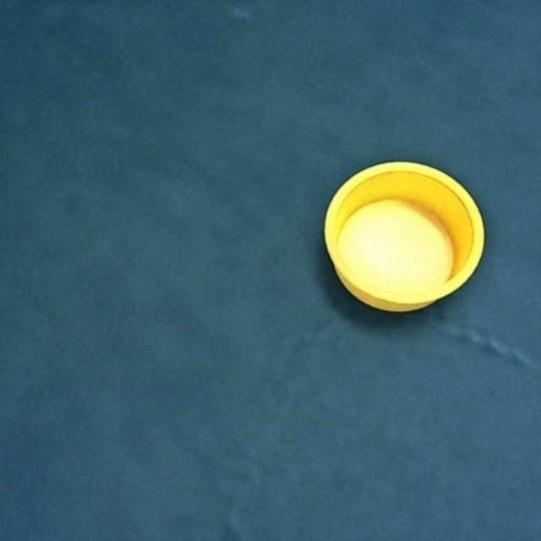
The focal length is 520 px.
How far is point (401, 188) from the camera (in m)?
0.175
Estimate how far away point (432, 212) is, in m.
0.178
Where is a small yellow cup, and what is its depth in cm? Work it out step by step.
Pixel: (395, 232)
Opposite edges: (335, 267), (472, 199)
Span in pixels = √((472 - 335)² + (267 - 199)²) = 153 px
Real span ≈ 4.7 cm
Depth = focal length · real span / span in pixels = 520 · 4.7 / 153 = 16.0 cm
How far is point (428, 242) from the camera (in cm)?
17.5
